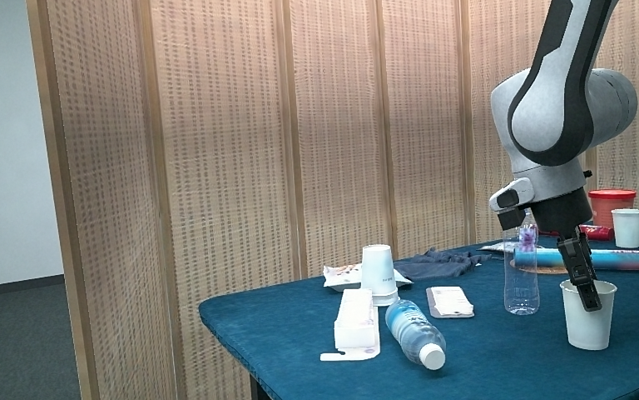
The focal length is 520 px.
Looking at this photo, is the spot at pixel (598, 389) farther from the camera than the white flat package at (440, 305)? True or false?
false
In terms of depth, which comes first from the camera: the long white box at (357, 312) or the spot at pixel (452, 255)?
long white box at (357, 312)
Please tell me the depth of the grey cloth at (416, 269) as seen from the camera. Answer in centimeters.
116.4
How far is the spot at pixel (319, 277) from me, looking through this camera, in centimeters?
120.4
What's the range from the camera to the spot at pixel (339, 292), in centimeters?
108.5
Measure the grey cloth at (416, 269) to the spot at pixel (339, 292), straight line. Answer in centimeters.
19.6
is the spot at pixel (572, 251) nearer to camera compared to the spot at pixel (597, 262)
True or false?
true
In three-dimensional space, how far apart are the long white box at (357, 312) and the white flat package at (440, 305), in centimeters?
18.2
